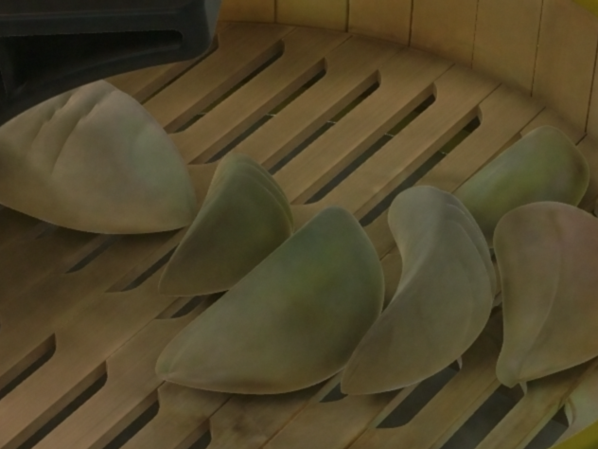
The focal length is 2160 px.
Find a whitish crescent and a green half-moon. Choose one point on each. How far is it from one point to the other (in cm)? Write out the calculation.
Whitish crescent: at (401, 347), depth ≈ 44.4 cm
Green half-moon: at (262, 322), depth ≈ 44.3 cm
Gap in the image plane ≈ 2.9 cm
Depth gap = 44.4 - 44.3 = 0.1 cm
Total distance = sqrt(gap in the image plane^2 + depth gap^2) = sqrt(2.9^2 + 0.1^2) = 2.9 cm
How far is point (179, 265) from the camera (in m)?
0.47
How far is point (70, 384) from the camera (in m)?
0.46
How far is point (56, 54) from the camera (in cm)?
38.5
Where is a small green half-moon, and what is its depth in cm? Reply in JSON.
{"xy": [236, 220], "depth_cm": 46.9}
